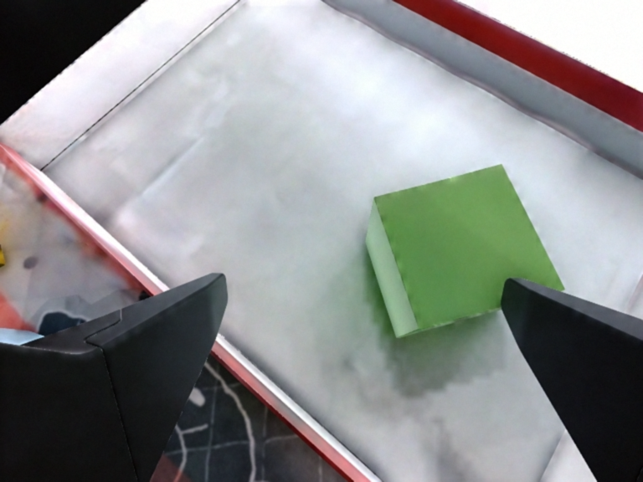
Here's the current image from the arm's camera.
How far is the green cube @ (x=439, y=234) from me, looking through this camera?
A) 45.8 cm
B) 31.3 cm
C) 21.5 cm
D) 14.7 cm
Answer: D)
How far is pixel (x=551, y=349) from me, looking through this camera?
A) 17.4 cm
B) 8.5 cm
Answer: B)
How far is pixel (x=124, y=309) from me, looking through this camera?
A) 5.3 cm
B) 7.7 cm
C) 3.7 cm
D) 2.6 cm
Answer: B)
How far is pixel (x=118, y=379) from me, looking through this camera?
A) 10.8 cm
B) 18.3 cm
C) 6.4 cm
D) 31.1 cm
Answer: C)
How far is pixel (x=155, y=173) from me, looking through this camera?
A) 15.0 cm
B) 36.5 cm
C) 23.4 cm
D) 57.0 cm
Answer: C)
